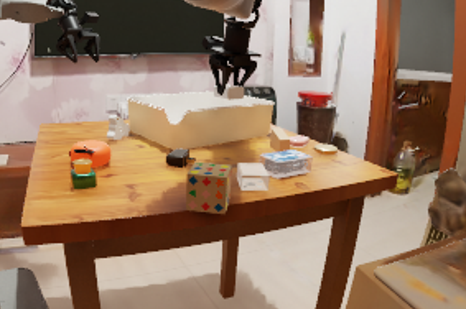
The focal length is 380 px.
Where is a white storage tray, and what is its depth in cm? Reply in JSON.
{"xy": [206, 119], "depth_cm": 83.5}
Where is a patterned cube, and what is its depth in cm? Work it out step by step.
Location: (208, 183)
Edges: (206, 211), (209, 162)
Size in the image = sqrt((209 - 206)^2 + (211 - 162)^2) = 49 px
Real size ≈ 7.1 cm
Depth = focal length * real size / size in the image = 380 * 7.1 / 49 = 55.1 cm
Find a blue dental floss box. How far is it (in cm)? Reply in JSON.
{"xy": [280, 158], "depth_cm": 67.1}
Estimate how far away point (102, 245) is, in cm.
53.2
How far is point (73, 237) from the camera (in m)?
0.463
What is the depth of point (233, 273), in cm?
129.3
